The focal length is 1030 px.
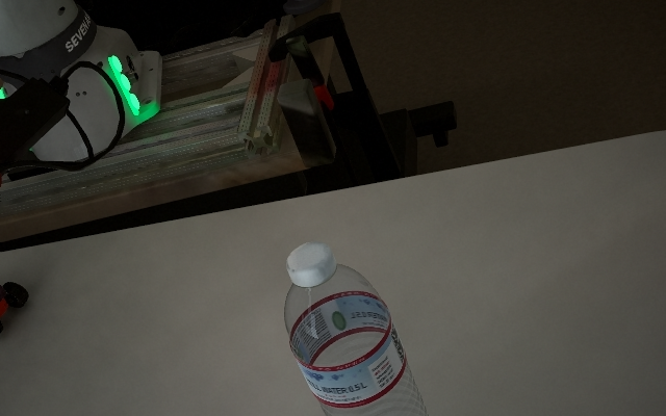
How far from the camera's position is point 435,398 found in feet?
2.45

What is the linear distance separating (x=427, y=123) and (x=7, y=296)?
1.43 meters

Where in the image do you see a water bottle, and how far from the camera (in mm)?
[365,341], 605 mm

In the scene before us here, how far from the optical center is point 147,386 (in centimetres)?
85.6

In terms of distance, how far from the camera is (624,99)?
7.415 feet

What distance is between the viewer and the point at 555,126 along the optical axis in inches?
89.07

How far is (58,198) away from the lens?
121.4 cm

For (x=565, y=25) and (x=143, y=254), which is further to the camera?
(x=565, y=25)

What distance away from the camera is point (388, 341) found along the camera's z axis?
2.031ft

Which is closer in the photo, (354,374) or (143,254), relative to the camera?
(354,374)

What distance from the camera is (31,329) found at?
971 millimetres

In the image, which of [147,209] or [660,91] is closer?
[147,209]

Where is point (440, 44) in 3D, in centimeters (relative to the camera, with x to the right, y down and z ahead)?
(28.2, -43.0, 270.9)

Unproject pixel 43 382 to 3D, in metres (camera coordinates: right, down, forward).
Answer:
(-0.253, 0.152, 0.903)

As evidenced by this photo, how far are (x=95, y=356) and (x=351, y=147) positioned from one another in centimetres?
123.6

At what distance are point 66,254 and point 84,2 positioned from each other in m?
0.33

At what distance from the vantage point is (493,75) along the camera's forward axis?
2.51m

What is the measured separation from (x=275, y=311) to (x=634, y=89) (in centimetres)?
160.7
